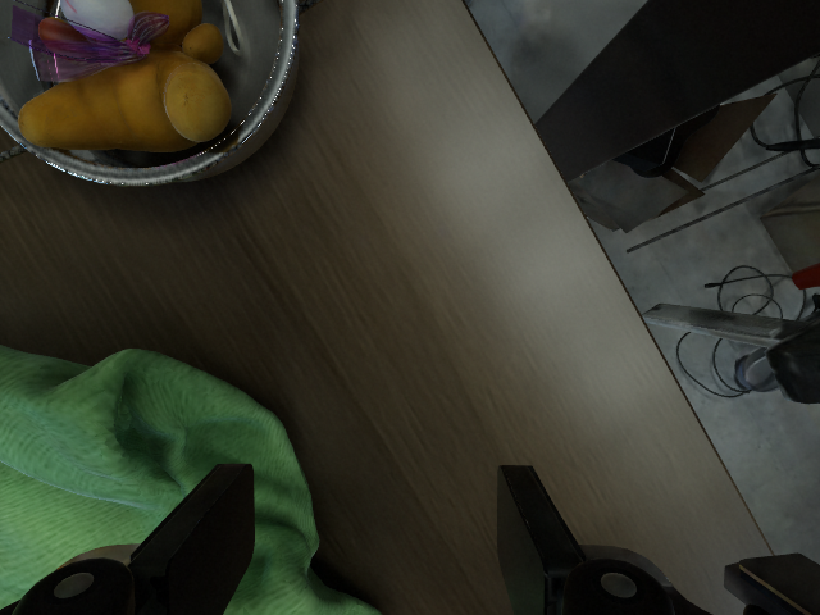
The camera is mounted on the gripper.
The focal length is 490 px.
Question: In this image, how far are the gripper's fingertips from the orange plush toy near (131,106) in cm? Tell me briefly.
Answer: Measured from the fingertips, the orange plush toy near (131,106) is 12.9 cm away.

Question: In this image, how far are the gripper's fingertips from pixel (305,145) in cm? Tell me briefly.
Answer: Measured from the fingertips, pixel (305,145) is 12.4 cm away.

Question: In this image, how far are the gripper's fingertips from pixel (404,213) in cm? Tell me briefly.
Answer: Measured from the fingertips, pixel (404,213) is 10.3 cm away.

Question: In this image, how far are the gripper's fingertips from pixel (411,78) in cm? Tell me briefly.
Answer: Measured from the fingertips, pixel (411,78) is 14.0 cm away.

